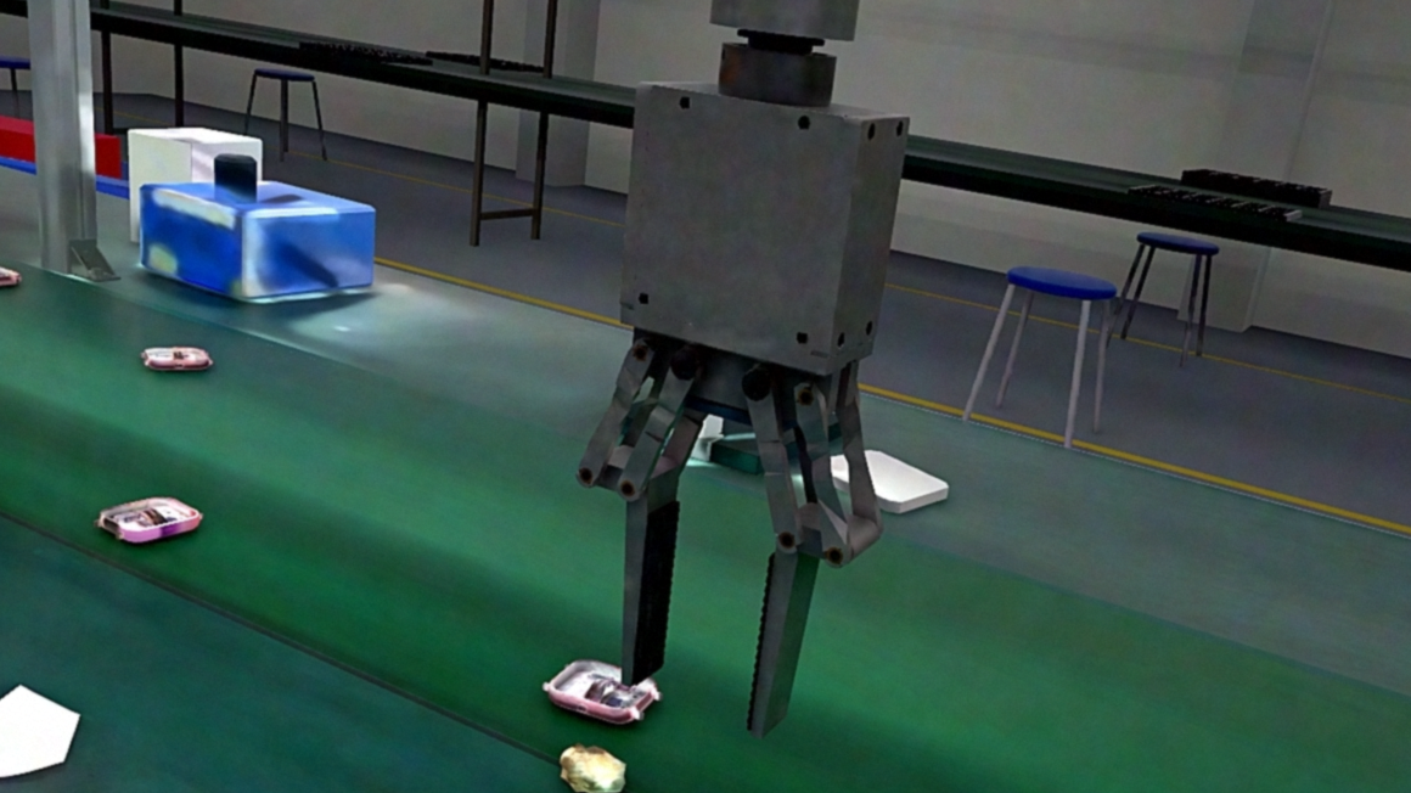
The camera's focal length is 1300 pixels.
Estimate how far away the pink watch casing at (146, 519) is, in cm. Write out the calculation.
Actual span ≈ 4.8 cm
Edge pixels: (107, 529), (194, 509)
Apparent span = sqrt((194 - 107)^2 + (529 - 509)^2) = 89 px
Distance from the camera = focal length * actual span / apparent span = 1300 * 4.8 / 89 = 70.1 cm
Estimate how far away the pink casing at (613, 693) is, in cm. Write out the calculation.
Actual span ≈ 4.8 cm
Edge pixels: (556, 676), (648, 705)
Apparent span = sqrt((648 - 556)^2 + (705 - 676)^2) = 96 px
Distance from the camera = focal length * actual span / apparent span = 1300 * 4.8 / 96 = 65.0 cm
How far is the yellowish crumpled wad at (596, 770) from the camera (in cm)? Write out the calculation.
Actual span ≈ 2.7 cm
Edge pixels: (560, 764), (623, 775)
Apparent span = sqrt((623 - 560)^2 + (775 - 764)^2) = 64 px
Distance from the camera = focal length * actual span / apparent span = 1300 * 2.7 / 64 = 54.8 cm
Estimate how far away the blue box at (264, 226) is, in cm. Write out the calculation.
Actual span ≈ 23.2 cm
Edge pixels: (139, 226), (374, 226)
Apparent span = 374 - 139 = 235 px
Distance from the camera = focal length * actual span / apparent span = 1300 * 23.2 / 235 = 128.3 cm
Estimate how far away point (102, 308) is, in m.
1.187
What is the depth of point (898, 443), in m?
1.112
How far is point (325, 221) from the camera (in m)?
1.332
